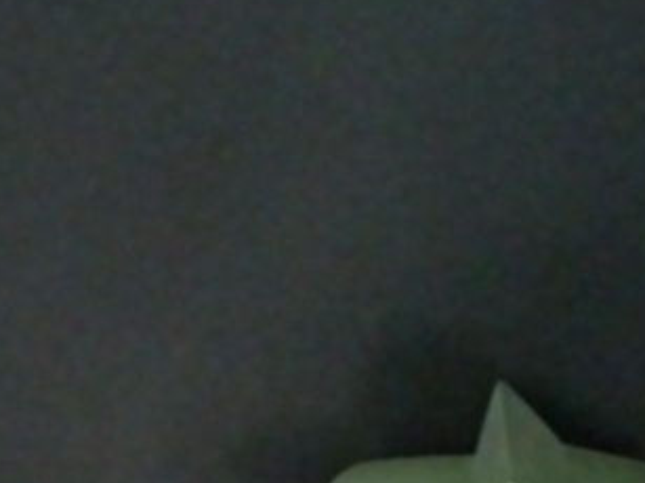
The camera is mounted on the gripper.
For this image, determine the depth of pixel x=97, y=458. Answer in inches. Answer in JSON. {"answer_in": 8.1}
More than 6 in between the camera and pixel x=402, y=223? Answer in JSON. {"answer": true}
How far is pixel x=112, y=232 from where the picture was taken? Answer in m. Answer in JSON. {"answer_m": 0.191}
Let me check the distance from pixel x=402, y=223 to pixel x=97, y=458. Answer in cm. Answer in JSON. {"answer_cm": 4.9}
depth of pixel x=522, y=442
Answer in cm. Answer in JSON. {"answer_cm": 18.1}
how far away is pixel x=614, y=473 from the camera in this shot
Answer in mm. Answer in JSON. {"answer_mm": 194}
